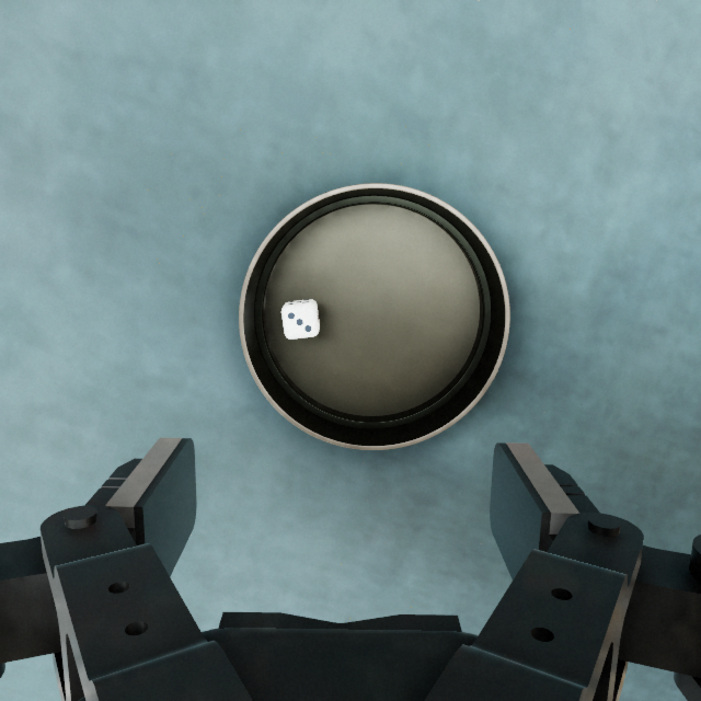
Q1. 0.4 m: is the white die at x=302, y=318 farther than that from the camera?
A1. no

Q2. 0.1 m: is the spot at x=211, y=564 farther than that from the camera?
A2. yes

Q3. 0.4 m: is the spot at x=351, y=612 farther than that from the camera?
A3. no

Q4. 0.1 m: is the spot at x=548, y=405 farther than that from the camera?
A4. yes

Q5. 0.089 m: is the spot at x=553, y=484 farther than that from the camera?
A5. yes

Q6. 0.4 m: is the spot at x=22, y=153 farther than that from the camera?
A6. no

